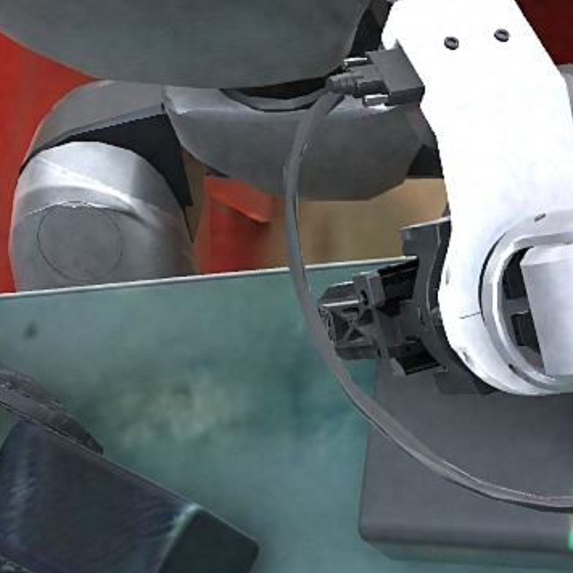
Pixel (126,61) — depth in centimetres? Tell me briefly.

Around 95 centimeters.

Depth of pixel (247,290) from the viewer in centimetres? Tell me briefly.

Roughly 101 centimeters.

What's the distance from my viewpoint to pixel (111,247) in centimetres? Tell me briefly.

About 115 centimeters from the camera.

